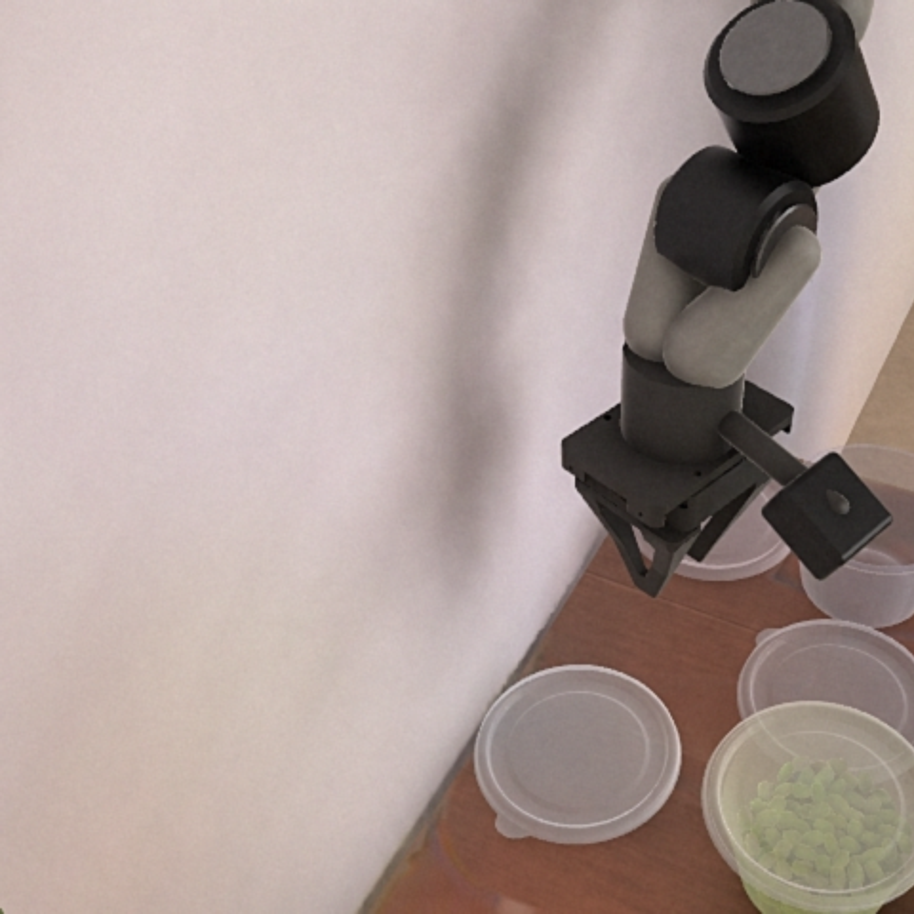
Tell me the width of the translucent lid at (551,741) in the real world. Report lengths in inches.
4.7in
Camera distance of the translucent lid at (551,741) (inches)?
28.8in
